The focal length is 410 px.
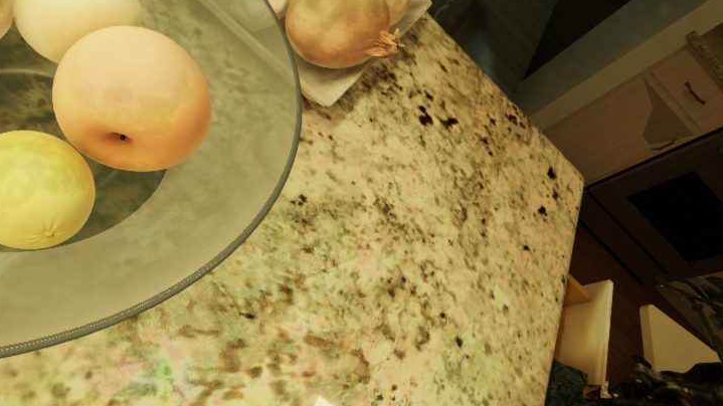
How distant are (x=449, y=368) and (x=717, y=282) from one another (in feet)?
1.019

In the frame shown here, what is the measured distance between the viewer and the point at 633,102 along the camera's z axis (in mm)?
1787

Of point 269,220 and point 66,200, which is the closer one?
point 66,200

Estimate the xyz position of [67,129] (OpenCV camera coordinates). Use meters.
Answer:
(-0.161, -0.041, 0.226)

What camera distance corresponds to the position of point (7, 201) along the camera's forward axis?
0.191 metres

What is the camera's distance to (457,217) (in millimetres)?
449

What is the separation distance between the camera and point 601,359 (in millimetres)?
579

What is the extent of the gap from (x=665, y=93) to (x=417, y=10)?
5.648 feet

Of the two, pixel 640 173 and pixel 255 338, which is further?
pixel 640 173

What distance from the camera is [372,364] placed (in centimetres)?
33.0

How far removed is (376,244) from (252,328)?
13.5cm

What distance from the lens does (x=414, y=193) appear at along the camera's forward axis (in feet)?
1.410

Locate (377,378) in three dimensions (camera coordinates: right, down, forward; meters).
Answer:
(0.013, 0.140, 0.328)

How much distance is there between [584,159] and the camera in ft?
6.774

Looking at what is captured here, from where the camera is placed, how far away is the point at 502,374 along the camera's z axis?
39.7 centimetres

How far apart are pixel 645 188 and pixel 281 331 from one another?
2218 millimetres

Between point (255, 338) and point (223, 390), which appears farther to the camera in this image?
point (255, 338)

